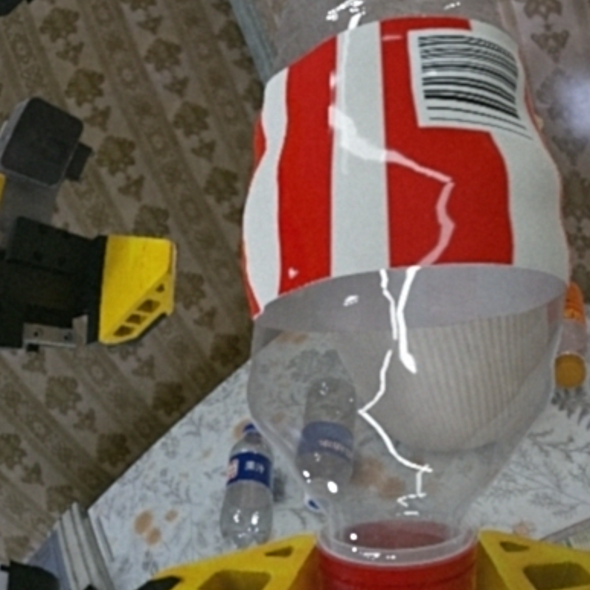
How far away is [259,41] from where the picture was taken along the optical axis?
67.8 centimetres

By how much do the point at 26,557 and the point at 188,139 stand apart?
797 millimetres

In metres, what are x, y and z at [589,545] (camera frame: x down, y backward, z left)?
(0.162, -0.181, -0.195)

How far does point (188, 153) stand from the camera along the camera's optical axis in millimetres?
677

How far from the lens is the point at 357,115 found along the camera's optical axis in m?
0.07

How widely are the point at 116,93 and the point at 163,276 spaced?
58.0 centimetres

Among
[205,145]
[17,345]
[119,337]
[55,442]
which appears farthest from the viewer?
[205,145]

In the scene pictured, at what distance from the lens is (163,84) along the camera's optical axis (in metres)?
0.63

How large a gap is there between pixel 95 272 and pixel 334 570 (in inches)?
7.99

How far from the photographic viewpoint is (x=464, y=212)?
60 mm

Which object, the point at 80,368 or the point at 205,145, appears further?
the point at 205,145

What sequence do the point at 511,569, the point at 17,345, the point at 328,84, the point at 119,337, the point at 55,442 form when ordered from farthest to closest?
the point at 55,442, the point at 119,337, the point at 17,345, the point at 328,84, the point at 511,569

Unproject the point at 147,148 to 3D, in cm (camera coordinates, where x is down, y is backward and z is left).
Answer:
(-25.2, -63.4, 25.3)

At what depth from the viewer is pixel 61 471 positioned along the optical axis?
0.59 metres

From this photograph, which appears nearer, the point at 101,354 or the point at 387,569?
the point at 387,569

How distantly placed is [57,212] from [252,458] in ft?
1.56

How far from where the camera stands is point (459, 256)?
5.9 cm

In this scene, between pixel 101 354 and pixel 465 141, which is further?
pixel 101 354

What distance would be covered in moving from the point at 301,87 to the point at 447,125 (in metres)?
0.04

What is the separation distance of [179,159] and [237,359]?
0.39 metres

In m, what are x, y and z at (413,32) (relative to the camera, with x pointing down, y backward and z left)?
(-0.060, -0.076, -0.022)

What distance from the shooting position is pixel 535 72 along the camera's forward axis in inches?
15.05

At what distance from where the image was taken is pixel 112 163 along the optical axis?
1.983 feet
